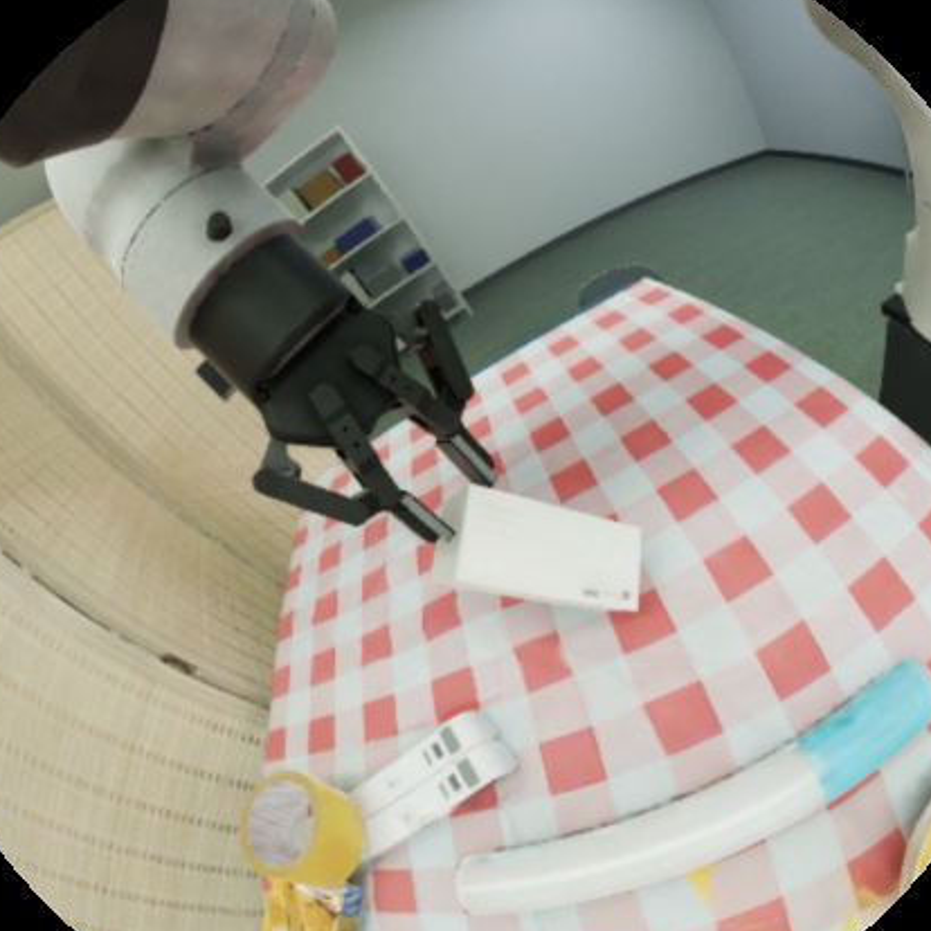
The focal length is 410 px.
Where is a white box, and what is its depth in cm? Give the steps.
Location: (540, 556)
Endpoints: (532, 600), (549, 503)
Apparent span = sqrt((549 - 532)^2 + (600 - 503)^2) = 98 px
True span: about 5.7 cm
Distance from the camera = focal length * true span / apparent span = 410 * 5.7 / 98 = 23.8 cm
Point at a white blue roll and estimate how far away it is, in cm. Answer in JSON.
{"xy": [675, 828], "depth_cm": 13.5}
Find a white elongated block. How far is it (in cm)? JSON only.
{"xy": [399, 812], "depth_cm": 23.4}
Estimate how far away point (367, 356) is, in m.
0.183
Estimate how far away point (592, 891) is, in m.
0.132
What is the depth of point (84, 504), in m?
0.412
